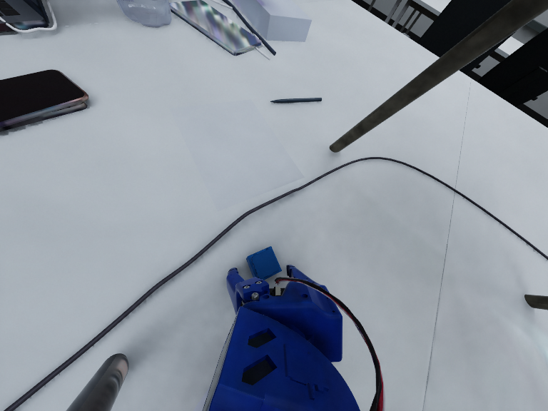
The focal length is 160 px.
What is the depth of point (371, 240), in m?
0.27
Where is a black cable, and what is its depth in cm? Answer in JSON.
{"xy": [93, 341], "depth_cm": 14.3}
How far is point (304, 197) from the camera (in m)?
0.27
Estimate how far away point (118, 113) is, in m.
0.25
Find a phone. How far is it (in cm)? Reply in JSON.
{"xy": [46, 84], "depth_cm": 22.6}
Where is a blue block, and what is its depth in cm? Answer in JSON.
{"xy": [261, 270], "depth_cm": 18.3}
